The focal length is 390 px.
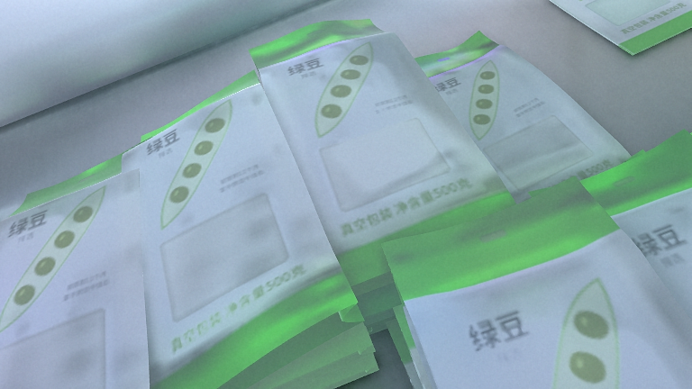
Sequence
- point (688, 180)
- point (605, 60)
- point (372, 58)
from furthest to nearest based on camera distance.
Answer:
point (605, 60) → point (372, 58) → point (688, 180)

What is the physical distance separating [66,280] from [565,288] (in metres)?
0.32

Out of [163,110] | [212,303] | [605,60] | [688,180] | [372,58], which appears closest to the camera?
[212,303]

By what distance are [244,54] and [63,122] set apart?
289 millimetres

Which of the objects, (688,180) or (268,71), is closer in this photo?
(688,180)

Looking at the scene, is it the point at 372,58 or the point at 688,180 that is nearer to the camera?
the point at 688,180

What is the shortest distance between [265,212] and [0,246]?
21.6 cm

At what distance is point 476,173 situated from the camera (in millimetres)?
263

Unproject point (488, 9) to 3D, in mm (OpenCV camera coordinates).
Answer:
(204, -265, 558)

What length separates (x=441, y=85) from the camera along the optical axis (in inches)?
17.60

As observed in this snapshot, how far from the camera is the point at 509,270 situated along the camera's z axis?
225 mm

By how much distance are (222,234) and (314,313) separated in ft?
0.29

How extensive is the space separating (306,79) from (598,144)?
28.0 centimetres

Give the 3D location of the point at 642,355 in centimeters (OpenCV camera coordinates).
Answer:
(14.7, 8.0, 19.3)

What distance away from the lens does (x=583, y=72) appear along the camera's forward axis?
465 mm

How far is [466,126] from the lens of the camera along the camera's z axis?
40.9 centimetres

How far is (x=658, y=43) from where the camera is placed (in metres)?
0.47

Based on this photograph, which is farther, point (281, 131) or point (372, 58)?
point (372, 58)

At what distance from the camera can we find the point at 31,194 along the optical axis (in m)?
0.37

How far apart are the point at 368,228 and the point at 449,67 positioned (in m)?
0.30

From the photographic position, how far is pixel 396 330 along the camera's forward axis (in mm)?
293

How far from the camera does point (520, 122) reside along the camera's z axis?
39.9 cm

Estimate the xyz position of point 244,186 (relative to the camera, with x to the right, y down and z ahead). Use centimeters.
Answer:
(-7.2, -0.5, 27.8)
